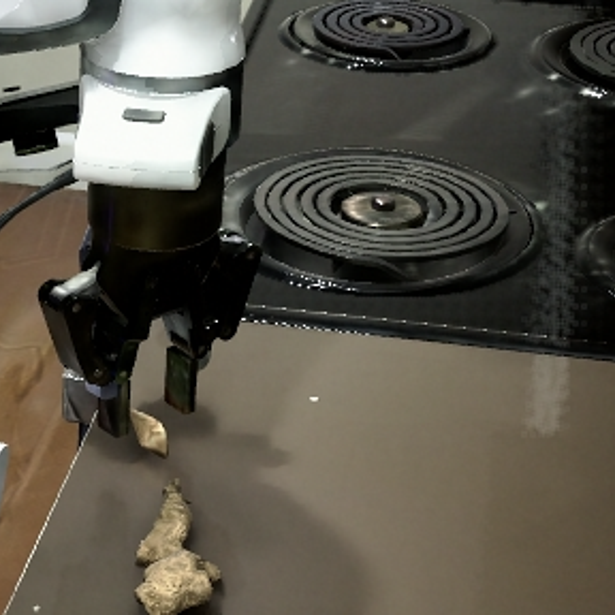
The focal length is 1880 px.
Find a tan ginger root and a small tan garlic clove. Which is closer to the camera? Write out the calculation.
Tan ginger root: at (182, 586), depth ≈ 95.6 cm
Small tan garlic clove: at (154, 428), depth ≈ 109.0 cm
Depths: 95.6 < 109.0
Closer: tan ginger root
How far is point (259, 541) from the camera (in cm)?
102.7
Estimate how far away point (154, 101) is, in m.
0.957
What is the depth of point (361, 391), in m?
1.172
